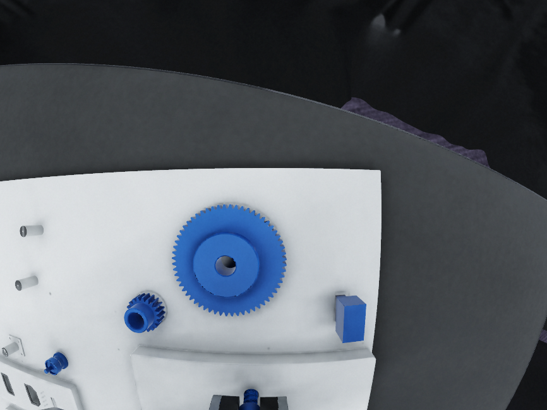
> Looking at this photo, is the wide blue plug at pixel (x=347, y=316) farther from the camera than the surface at (x=451, y=321)?
no
> Looking at this photo, is the surface at (x=36, y=167) farther from the camera than the small blue connector at pixel (x=53, y=363)?
yes
> What's the range from the camera to the surface at (x=532, y=213)? Tell me briefly.
Looks like 6.9 inches.
> I'm wondering how far the surface at (x=169, y=307) is from the surface at (x=532, y=213). Tell me briefly.
About 11.5 inches, straight-line.
